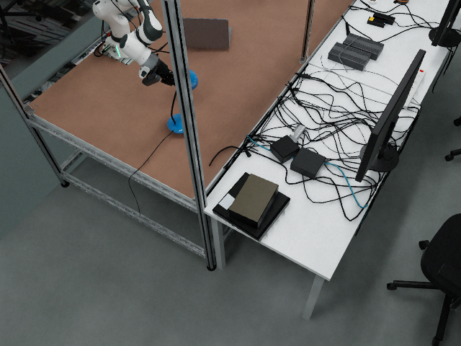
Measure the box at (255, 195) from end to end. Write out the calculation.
Real span ~ 23.7 cm
Opposite edges: (241, 222), (265, 179)
Span in pixels = sqrt((265 - 241)**2 + (222 - 179)**2) = 49 px
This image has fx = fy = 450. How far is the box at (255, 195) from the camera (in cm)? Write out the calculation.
Distance from the camera = focal length * real span / span in pixels = 450 * 23.7 / 49 = 217.7 cm
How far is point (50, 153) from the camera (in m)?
2.905
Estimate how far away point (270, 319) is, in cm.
260.8
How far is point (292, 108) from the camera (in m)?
2.563
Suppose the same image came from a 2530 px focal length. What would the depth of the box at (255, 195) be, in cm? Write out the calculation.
Distance from the camera = focal length * real span / span in pixels = 2530 * 23.7 / 49 = 1223.7 cm
